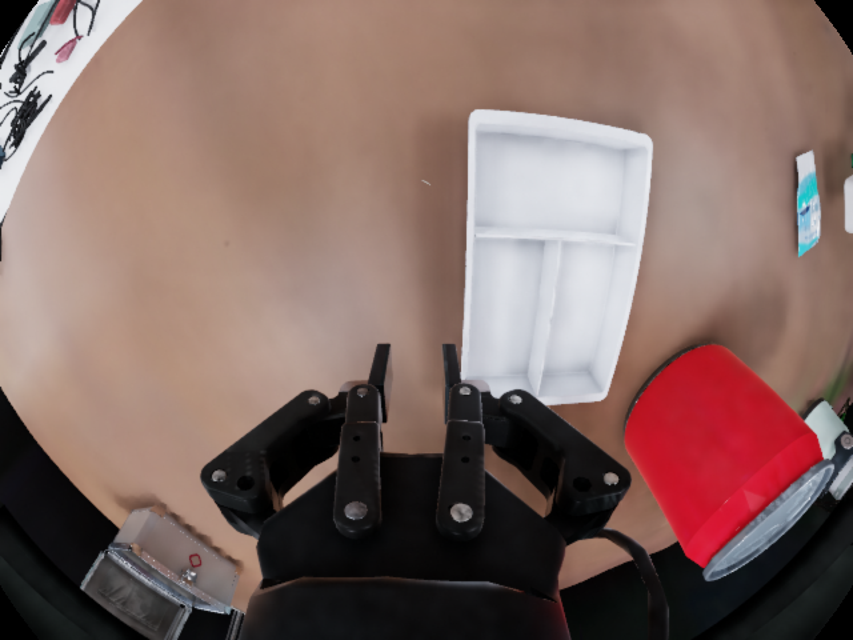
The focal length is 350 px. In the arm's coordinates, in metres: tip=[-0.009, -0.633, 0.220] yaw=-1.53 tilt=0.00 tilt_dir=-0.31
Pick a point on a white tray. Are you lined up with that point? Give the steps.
White tray: at (552, 330)
Going straight down, the gripper lands at: (420, 283)
Gap right in the image: about 0.119 m
Gap up in the image: about -0.043 m
Image right, in the arm's axes = (cos(yaw), sin(yaw)) = (cos(-1.53), sin(-1.53)) = (0.041, -0.999)
Image up, in the arm's axes = (-sin(yaw), cos(yaw)) = (0.999, 0.041)
Move = gap right * image right + gap up * image up = 0.119 * (0.041, -0.999) + (-0.043) * (0.999, 0.041) = (-0.038, -0.121) m
New position = tip + move = (-0.009, -0.633) + (-0.038, -0.121) = (-0.047, -0.754) m
Length of the move = sqrt((-0.038)^2 + (-0.121)^2) = 0.127 m
Lined up (within 0.02 m)? 0.127 >= 0.02, so no
